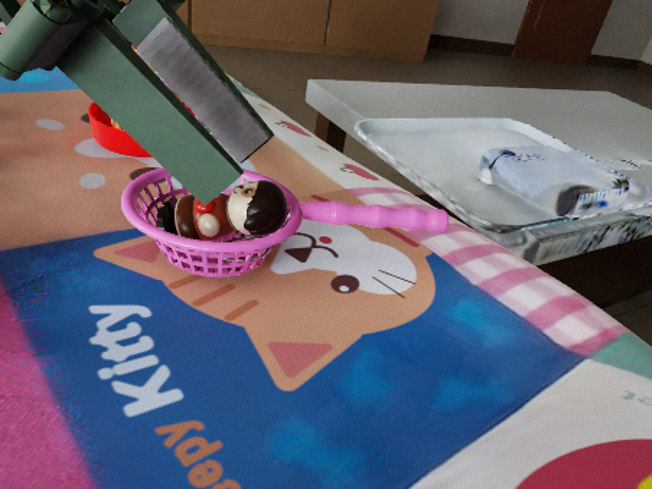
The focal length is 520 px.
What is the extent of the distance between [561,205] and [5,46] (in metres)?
0.600

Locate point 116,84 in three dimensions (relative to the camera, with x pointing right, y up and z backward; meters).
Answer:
(-0.077, 0.059, -0.213)

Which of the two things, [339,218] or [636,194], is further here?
[636,194]

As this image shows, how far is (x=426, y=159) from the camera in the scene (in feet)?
2.560

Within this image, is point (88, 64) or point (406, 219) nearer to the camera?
point (88, 64)

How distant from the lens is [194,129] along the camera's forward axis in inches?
8.61

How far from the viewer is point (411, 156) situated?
0.780 meters

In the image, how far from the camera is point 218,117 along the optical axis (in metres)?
0.273

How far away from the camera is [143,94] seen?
0.702ft

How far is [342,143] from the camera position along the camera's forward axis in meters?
1.086

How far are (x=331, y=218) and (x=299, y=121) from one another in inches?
69.68

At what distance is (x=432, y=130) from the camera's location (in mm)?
901

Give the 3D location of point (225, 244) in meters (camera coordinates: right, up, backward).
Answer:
(-0.041, -0.001, -0.227)

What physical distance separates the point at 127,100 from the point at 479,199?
55.0cm

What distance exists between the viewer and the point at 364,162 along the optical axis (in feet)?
5.794

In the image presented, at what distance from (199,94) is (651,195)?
77.7cm

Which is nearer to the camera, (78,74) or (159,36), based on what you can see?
(78,74)
